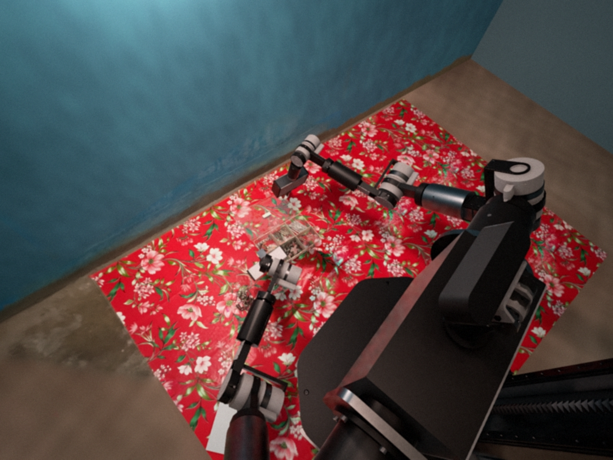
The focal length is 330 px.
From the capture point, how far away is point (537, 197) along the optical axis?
2.491ft

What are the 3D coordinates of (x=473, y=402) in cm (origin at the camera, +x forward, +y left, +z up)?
(47.5, -23.7, -24.5)

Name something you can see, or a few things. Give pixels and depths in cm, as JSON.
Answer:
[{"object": "clear compartment box", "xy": [260, 216], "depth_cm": 141.6}]

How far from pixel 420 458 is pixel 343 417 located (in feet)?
0.39

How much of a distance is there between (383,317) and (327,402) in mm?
383

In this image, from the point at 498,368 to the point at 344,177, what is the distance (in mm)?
763

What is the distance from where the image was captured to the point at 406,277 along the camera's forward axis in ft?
3.31

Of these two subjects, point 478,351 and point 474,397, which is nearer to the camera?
point 474,397

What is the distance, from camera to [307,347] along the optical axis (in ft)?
2.89

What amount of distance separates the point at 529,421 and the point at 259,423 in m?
0.49

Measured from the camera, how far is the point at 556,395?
0.57 m

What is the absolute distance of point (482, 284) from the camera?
380 mm

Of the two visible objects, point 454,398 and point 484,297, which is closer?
point 484,297

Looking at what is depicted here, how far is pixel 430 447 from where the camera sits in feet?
1.64

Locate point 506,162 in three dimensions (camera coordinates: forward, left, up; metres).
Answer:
(0.795, -0.477, 0.161)

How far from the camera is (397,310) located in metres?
0.69

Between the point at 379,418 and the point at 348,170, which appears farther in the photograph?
the point at 348,170

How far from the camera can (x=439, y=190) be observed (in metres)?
0.98
